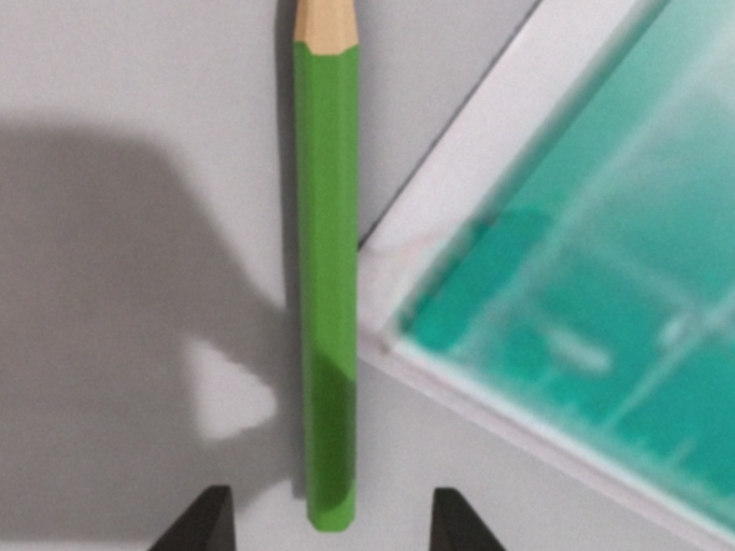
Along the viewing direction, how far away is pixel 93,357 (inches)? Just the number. 4.8
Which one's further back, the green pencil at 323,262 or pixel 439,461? pixel 439,461
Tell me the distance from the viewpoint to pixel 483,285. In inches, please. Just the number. 4.5
